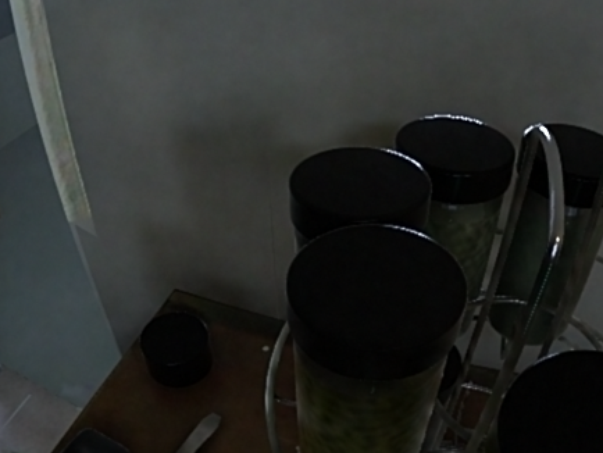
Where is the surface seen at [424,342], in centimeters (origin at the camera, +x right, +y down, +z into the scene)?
(2.6, 2.6, 11.0)

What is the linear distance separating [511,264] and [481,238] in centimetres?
2.9

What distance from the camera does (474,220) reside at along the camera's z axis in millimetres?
177

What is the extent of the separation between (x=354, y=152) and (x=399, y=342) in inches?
3.25

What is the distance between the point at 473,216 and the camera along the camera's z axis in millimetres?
175

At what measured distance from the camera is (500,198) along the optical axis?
0.181 metres

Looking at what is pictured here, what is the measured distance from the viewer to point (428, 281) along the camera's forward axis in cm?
12.4

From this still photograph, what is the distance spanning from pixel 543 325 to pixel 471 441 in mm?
81

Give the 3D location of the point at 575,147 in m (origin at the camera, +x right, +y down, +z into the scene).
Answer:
(0.103, -0.027, 0.177)

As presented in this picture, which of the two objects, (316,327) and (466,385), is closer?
(316,327)

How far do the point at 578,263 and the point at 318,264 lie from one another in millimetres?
103

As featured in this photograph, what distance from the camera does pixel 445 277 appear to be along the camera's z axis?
125 mm

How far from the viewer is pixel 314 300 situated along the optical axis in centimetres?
12.1

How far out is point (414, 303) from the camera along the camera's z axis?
119 mm

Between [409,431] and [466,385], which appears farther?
[466,385]

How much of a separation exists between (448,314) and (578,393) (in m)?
0.035

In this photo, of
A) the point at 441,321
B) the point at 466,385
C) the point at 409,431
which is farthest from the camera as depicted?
the point at 466,385

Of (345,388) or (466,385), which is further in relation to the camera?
(466,385)

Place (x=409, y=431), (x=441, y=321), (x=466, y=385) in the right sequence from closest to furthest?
(x=441, y=321)
(x=409, y=431)
(x=466, y=385)

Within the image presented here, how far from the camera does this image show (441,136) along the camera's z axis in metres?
0.184

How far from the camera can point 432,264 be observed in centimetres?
12.9

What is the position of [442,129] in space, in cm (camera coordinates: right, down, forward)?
(5.3, -3.5, 18.8)
